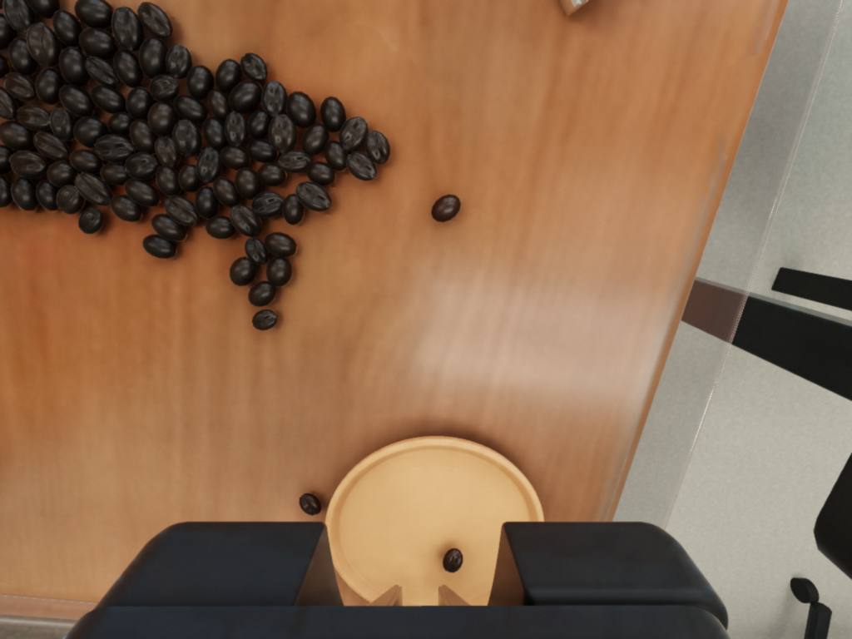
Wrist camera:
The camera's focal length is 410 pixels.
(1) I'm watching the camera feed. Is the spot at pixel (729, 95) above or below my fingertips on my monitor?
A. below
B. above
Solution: B
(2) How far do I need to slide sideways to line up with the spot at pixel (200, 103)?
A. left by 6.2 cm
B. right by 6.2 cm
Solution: A
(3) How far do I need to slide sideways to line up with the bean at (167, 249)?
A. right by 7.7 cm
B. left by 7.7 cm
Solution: B
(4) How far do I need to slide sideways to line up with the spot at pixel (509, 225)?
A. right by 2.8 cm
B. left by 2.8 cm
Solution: A
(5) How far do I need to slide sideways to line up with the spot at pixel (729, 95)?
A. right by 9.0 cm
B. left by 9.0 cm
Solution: A
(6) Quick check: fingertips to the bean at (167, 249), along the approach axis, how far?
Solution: 2.0 cm
